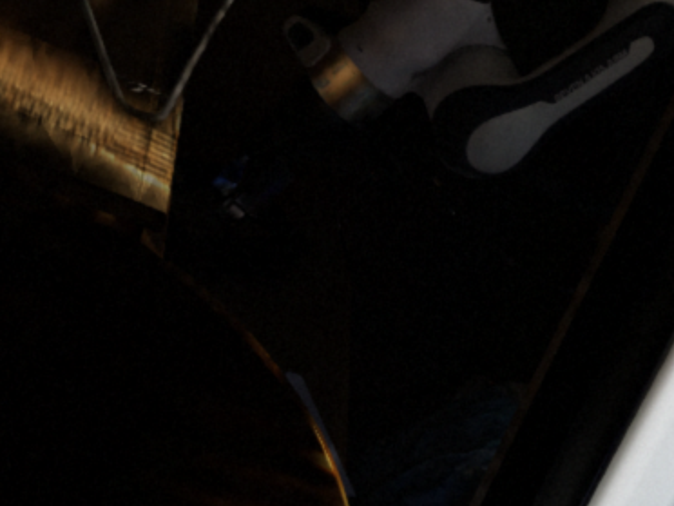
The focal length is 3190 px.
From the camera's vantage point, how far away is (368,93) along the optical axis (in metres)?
3.071

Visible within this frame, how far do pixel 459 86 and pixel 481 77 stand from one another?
2.3 centimetres

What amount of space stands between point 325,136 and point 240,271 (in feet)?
1.282

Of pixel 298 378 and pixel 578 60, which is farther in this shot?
pixel 298 378

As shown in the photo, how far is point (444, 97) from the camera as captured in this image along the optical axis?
3053 mm

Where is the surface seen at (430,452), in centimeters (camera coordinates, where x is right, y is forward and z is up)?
(9.6, 330.0, -20.6)

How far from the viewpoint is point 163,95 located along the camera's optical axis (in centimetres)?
269.0

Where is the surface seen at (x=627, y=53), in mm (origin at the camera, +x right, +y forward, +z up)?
(277, 3029, 190)

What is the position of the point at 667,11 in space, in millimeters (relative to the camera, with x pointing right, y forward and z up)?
(315, 3030, 229)

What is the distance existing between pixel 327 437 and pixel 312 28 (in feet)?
1.383

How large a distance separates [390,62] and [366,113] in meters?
0.059

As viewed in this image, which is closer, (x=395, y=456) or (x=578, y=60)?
(x=578, y=60)

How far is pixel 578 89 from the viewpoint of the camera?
3033mm

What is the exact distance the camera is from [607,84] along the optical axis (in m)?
3.042

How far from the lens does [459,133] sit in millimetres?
3024

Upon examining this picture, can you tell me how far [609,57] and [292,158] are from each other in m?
0.327

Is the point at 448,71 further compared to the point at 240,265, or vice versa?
the point at 240,265

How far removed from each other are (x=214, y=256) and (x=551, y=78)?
54.8 centimetres

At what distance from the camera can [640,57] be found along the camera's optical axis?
3.039m

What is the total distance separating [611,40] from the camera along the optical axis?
3.021m

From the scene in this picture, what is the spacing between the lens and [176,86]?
2.711m
